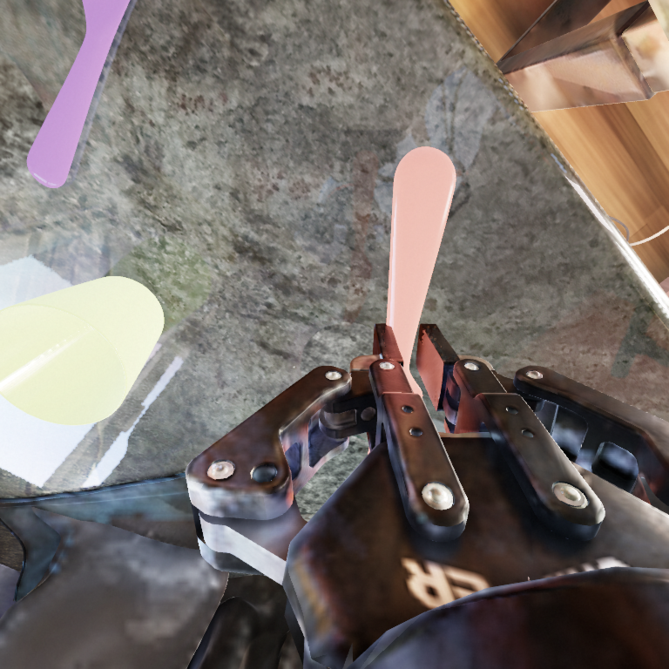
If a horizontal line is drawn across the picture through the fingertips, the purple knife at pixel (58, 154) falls above it.
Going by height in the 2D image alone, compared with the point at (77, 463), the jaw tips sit higher.
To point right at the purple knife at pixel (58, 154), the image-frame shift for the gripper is up.
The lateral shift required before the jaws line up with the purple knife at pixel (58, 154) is 19.6 cm left.
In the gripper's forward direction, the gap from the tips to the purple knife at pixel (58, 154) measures 10.3 cm.
